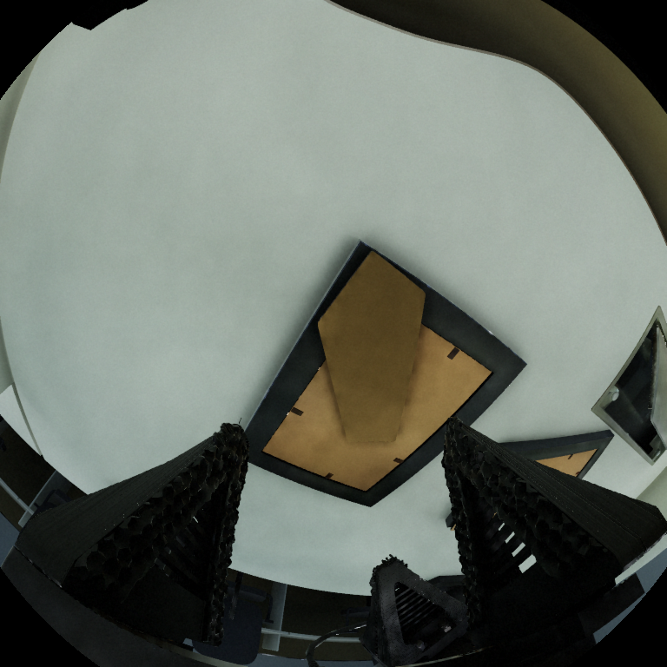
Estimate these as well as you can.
**Question:** How should I move — left/right, up/down — so the gripper aims at the spot at pixel (447,241) (centimeters)?
**Answer:** 6.0 cm to the right / 6.2 cm up

**Question:** In the direction the gripper is pointing, how far off is the spot at pixel (386,182) (centimeters)?
**Answer:** 8.4 cm

**Question:** For the next grasp on the spot at pixel (546,161), shift left or shift right?
**Answer:** right

